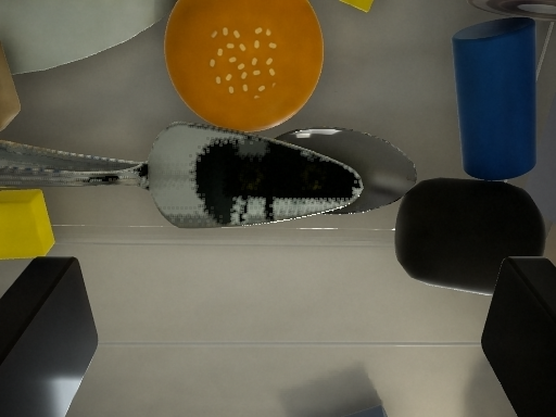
Sideways distance, fingertips to the blue cylinder located at (507, 86) in millimeters? Answer in JSON. Positive means right.
Answer:
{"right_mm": 82}
Say how the jaws should travel, in their own frame, to arrive at the spot at (216, 33). Measure in millimeters. Answer in JSON. Count right and down and forward as positive.
Answer:
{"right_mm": -25, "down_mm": -33, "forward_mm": 98}
am i left of the cake server located at (241, 166)
Answer in JSON.
Answer:
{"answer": false}
Estimate the distance from the camera to the blue cylinder located at (507, 86). Measure in millimeters. Answer in JSON.
Answer:
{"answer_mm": 167}
